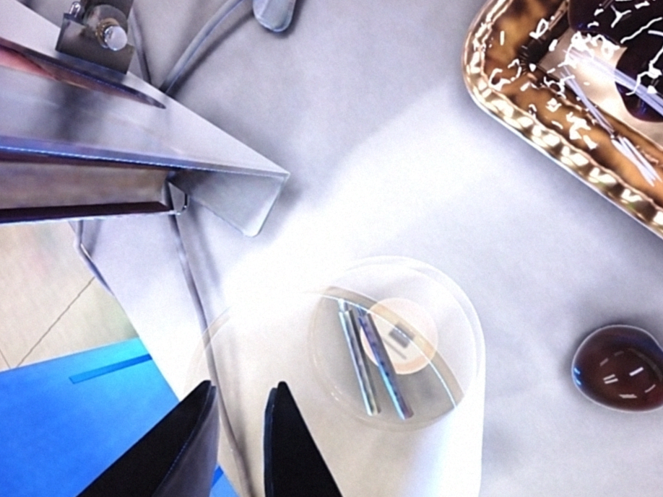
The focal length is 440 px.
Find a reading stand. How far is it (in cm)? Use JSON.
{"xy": [81, 68], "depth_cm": 15.4}
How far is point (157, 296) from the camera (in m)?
0.24
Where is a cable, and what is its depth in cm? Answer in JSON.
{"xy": [191, 52], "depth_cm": 20.2}
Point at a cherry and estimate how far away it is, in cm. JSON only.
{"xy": [621, 381], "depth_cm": 13.9}
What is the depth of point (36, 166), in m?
0.14
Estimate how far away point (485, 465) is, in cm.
18.1
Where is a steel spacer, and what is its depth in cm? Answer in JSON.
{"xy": [356, 350], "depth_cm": 18.2}
